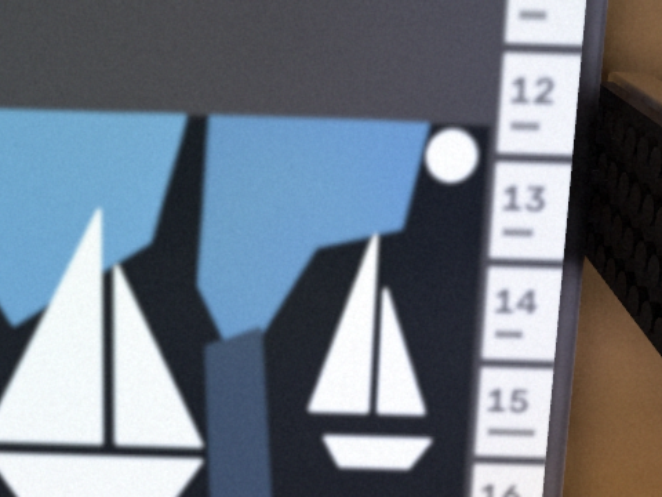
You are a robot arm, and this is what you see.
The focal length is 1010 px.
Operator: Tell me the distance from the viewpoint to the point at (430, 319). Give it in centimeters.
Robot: around 11.8 cm
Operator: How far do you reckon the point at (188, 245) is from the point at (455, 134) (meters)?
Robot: around 0.033 m
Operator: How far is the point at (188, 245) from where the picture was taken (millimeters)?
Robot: around 115 mm
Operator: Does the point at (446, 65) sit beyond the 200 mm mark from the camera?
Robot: nope
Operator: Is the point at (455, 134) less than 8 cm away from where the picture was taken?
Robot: nope
